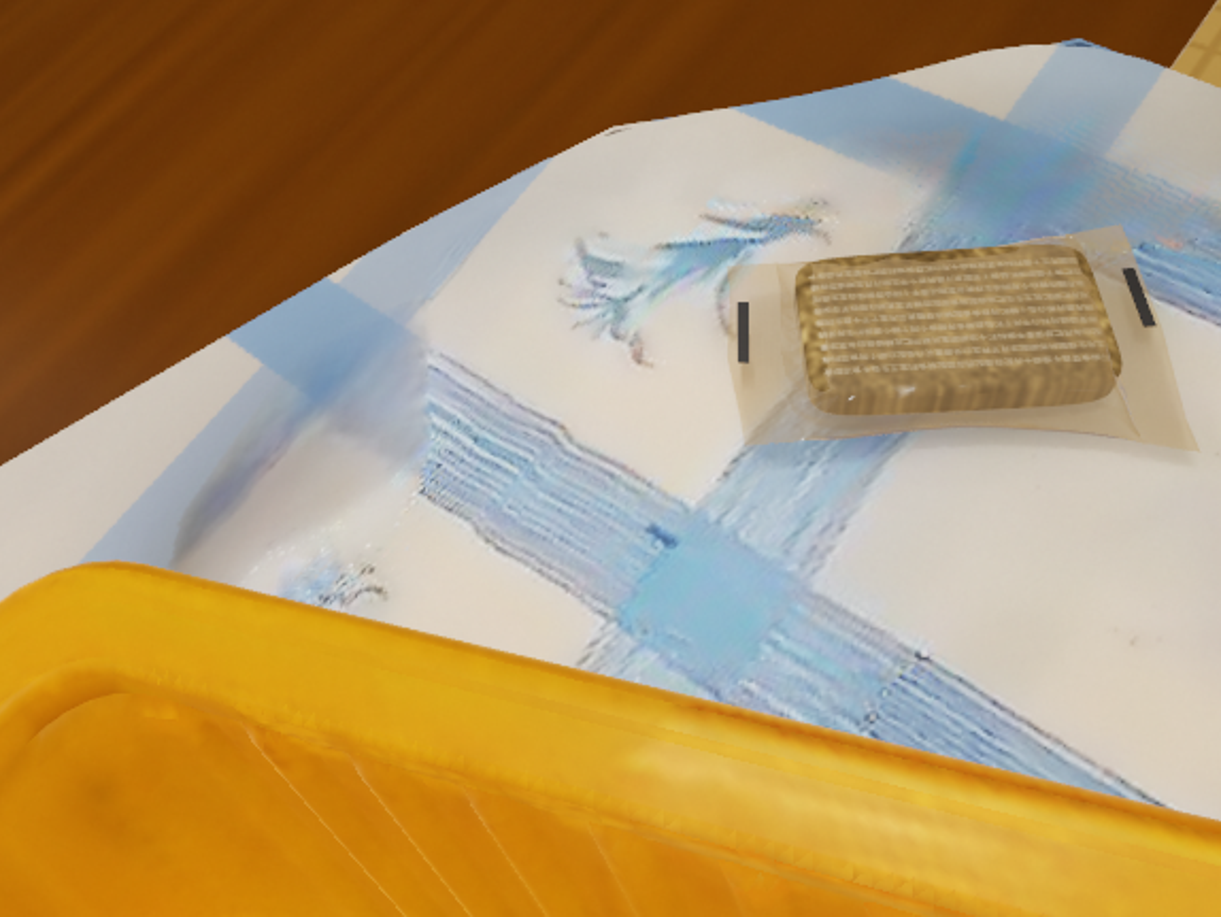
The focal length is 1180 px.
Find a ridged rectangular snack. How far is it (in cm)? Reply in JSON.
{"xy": [902, 326], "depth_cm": 23.5}
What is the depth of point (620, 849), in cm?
11.7
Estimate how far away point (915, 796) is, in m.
0.107
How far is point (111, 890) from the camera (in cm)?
14.5
